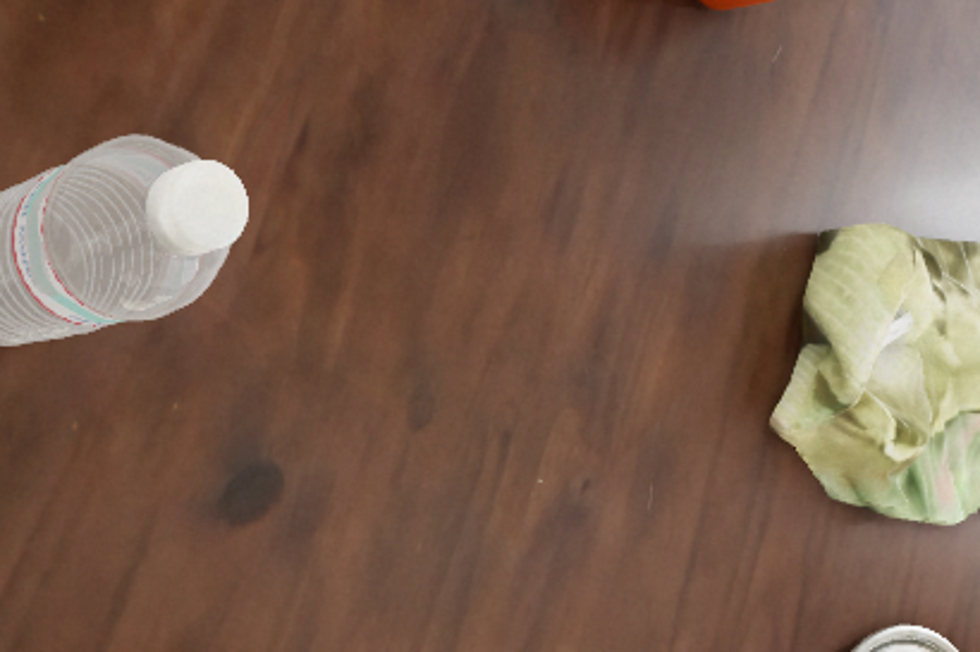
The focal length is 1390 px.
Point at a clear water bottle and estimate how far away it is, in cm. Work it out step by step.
Location: (75, 223)
Edges: (50, 169), (106, 324)
Apparent size = √((106 - 50)² + (324 - 169)²) = 165 px
Real size ≈ 6.0 cm
Distance = focal length × real size / apparent size = 1390 × 6.0 / 165 = 50.5 cm
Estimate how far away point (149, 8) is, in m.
0.661
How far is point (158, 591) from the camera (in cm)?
62.5
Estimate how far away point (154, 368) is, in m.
0.638
